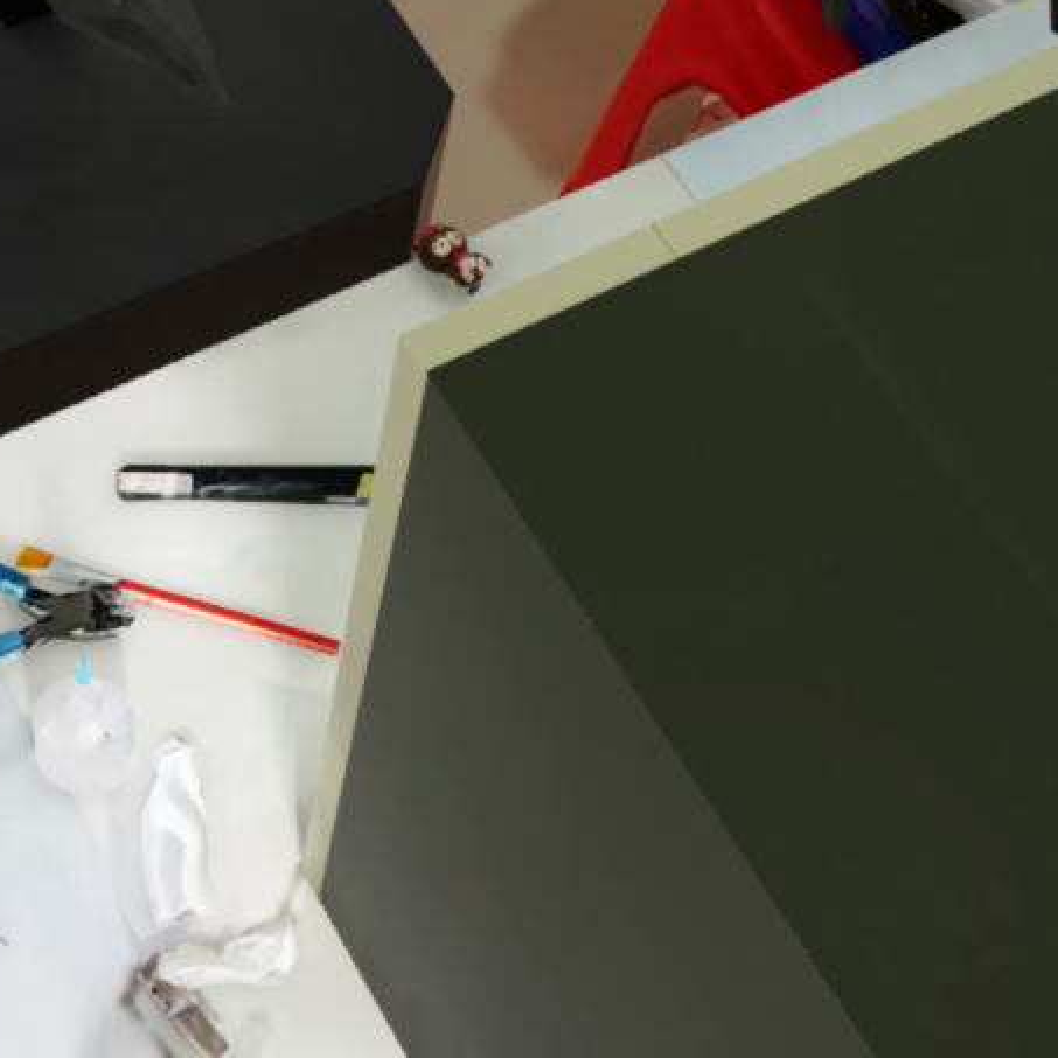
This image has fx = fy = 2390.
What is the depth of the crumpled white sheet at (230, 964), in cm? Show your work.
Real span ~ 5.4 cm
Edges: (168, 983), (293, 946)
Apparent span = sqrt((293 - 168)**2 + (983 - 946)**2) = 130 px
Distance = focal length * real span / apparent span = 2390 * 5.4 / 130 = 99.3 cm
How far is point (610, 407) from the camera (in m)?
0.615
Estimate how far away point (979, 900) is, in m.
0.549
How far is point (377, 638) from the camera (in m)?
0.753
